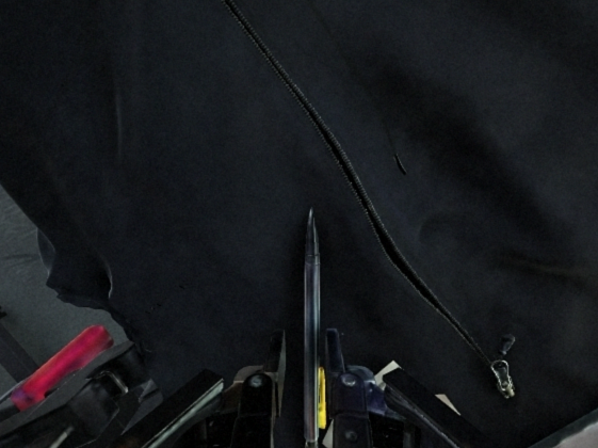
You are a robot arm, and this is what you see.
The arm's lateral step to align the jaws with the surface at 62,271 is 140 millimetres left.
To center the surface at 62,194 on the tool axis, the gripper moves 128 millimetres left and 80 millimetres up.
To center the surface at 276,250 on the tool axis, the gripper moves 16 millimetres left and 50 millimetres up.
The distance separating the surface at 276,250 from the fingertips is 54 millimetres.
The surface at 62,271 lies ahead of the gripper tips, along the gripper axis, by 19 millimetres.
